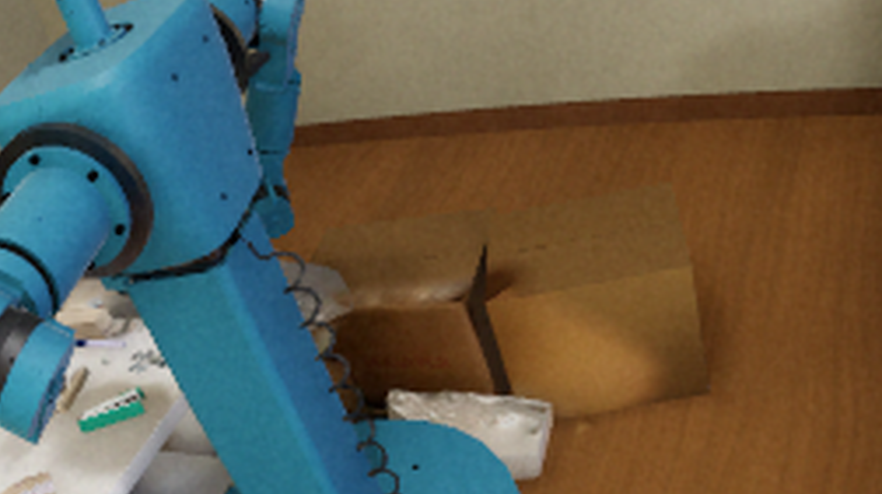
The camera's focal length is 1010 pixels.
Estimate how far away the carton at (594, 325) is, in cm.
201.1
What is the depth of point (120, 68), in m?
0.922
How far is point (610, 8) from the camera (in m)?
2.691
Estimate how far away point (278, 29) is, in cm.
136.0
